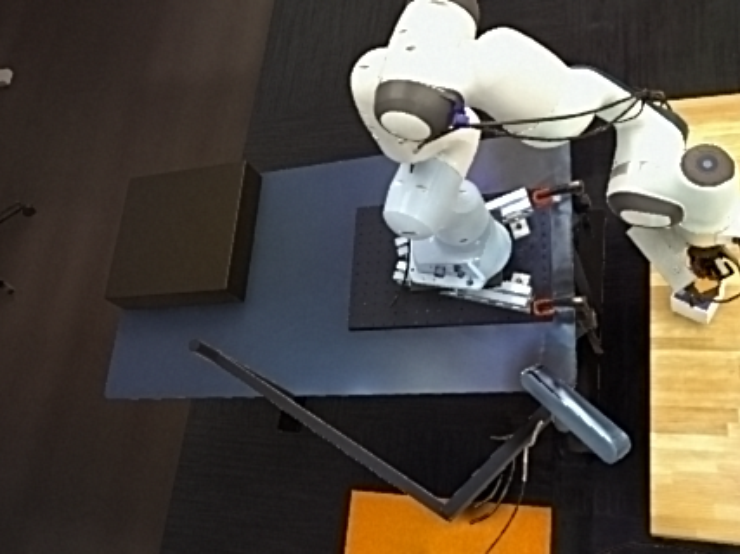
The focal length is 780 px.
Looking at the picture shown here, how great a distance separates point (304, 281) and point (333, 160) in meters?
1.14

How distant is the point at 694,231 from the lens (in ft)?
3.87

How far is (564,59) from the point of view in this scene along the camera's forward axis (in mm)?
2703

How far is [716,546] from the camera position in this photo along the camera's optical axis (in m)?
2.00

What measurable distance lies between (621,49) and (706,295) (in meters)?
1.47

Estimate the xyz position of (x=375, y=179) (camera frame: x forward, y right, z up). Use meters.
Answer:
(1.887, 0.012, 0.237)

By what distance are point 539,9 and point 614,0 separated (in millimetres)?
256

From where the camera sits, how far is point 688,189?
1.09m

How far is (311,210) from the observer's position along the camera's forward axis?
1.92m

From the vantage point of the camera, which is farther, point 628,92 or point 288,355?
point 288,355

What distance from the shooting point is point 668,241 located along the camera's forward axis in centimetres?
123.6

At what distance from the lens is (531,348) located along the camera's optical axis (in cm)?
158.5

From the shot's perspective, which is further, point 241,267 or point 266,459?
point 266,459

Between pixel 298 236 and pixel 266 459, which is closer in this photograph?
pixel 298 236

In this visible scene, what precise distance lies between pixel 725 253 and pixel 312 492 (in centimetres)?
158.7

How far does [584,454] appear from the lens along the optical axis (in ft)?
7.19

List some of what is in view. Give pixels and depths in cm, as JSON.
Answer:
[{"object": "white cube", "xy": [707, 309], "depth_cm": 145.0}, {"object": "dark box", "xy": [182, 250], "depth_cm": 190.9}]

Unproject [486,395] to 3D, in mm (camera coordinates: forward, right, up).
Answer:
(2355, 349, -357)
